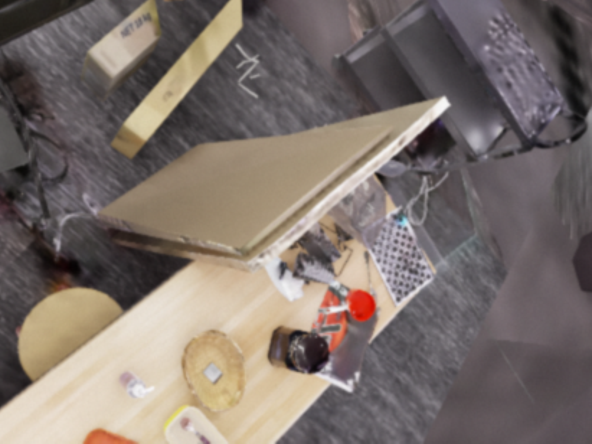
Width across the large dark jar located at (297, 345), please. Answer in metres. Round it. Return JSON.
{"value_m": 0.1}

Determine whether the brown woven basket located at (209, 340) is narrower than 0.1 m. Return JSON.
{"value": false}

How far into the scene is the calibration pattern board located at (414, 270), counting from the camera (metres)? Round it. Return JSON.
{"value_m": 1.9}

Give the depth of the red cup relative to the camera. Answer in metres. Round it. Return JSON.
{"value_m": 1.7}

